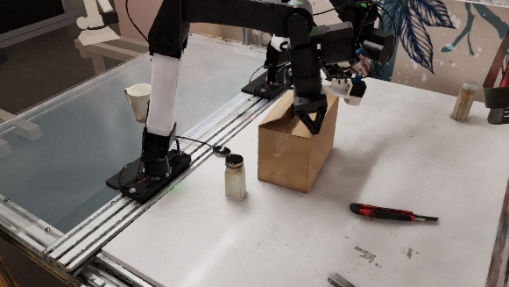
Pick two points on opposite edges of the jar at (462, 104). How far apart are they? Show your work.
Physical size ≈ 10.1 cm
Edge pixels: (456, 121), (468, 90)
Size in the image = √((468 - 456)² + (121 - 90)²) = 33 px
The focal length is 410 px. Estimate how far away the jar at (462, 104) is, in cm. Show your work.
Depth = focal length · physical size / size in the image = 410 · 10.1 / 33 = 125.5 cm
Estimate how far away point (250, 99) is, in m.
1.376
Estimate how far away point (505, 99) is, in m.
0.599
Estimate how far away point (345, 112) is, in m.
1.302
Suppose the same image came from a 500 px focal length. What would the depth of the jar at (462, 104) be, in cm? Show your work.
Depth = focal length · physical size / size in the image = 500 · 10.1 / 33 = 153.0 cm
